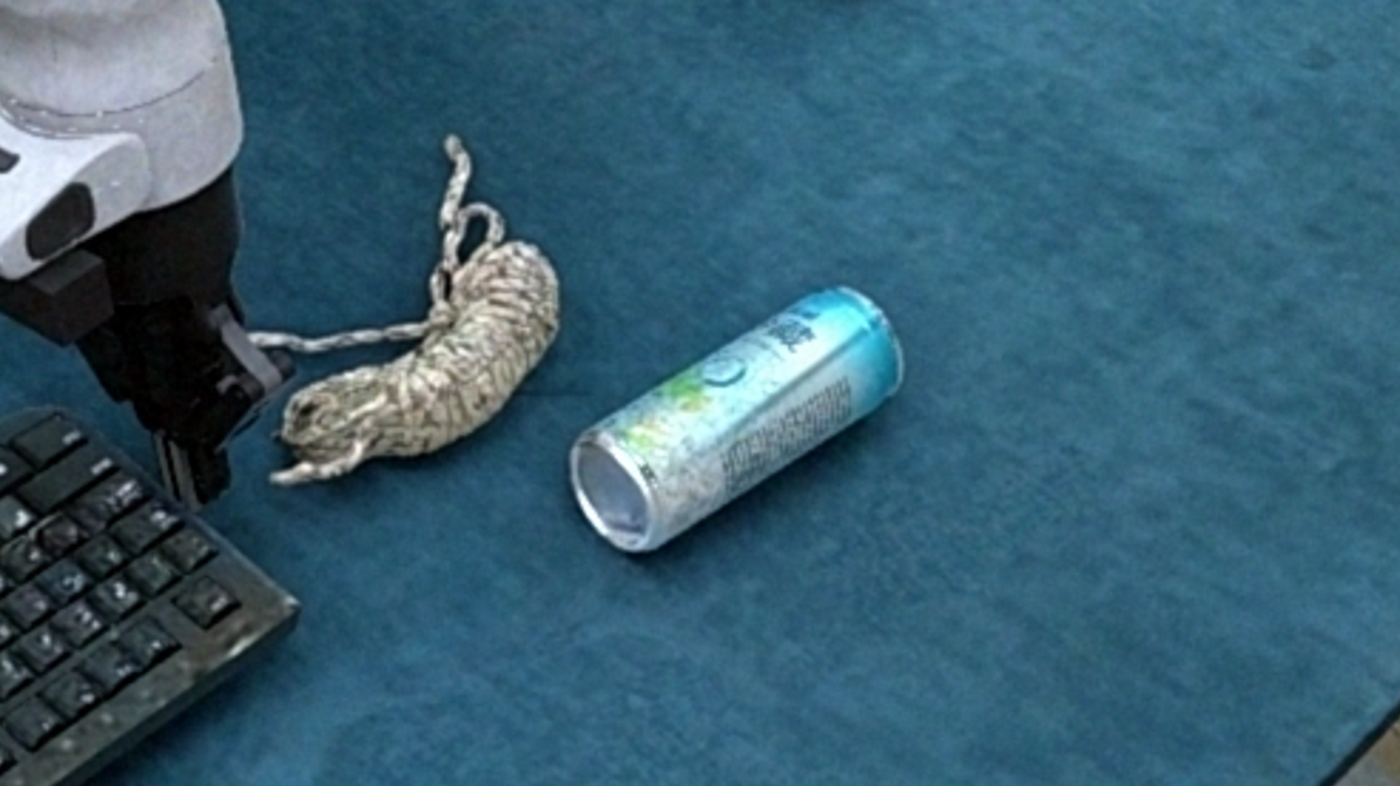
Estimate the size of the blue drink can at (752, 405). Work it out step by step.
Physical size ~ 15.6 cm
Edge pixels: (583, 512), (887, 322)
Size in the image = sqrt((887 - 583)**2 + (512 - 322)**2) = 358 px
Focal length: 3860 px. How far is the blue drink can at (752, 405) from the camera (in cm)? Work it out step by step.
Distance from the camera = focal length * physical size / size in the image = 3860 * 15.6 / 358 = 168.2 cm
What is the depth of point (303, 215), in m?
1.710
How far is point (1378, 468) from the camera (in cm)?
172.5
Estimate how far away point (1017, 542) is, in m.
1.660
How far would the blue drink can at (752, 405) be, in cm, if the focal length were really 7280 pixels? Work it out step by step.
Distance from the camera = focal length * physical size / size in the image = 7280 * 15.6 / 358 = 317.2 cm
